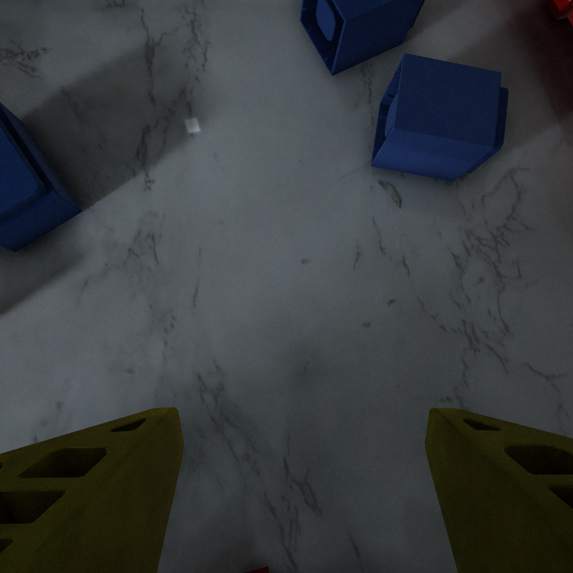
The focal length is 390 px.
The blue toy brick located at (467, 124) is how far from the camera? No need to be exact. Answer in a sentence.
That's 14 centimetres.

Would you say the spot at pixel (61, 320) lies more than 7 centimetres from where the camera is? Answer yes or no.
Yes

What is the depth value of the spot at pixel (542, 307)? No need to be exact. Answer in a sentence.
That's 17 centimetres.

